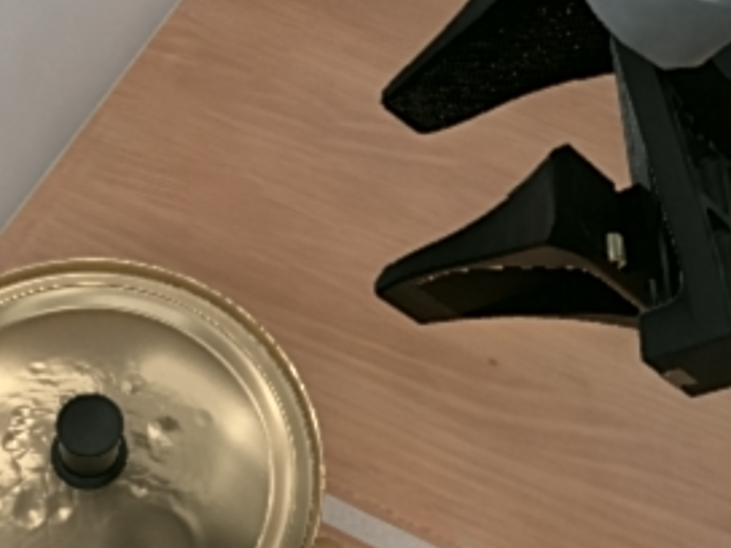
Prompt: How far is the point at (630, 500) away from the gold lid near (17, 519) in cm?
Response: About 27.1 cm.

Prompt: What's the camera depth reading for the gold lid near (17, 519) in cm?
Response: About 36.7 cm.

Prompt: Find the real distance, not the image one, between the point at (415, 6) and the point at (272, 374). I need it in cm.
Response: About 31.8 cm.

Prompt: Check whether the point at (272, 374) lies at a greater depth than the point at (415, 6). Reply YES or NO.
Response: NO.

Prompt: Determine the distance from the point at (294, 530) to the point at (404, 380). I need it in cm.
Response: About 13.7 cm.

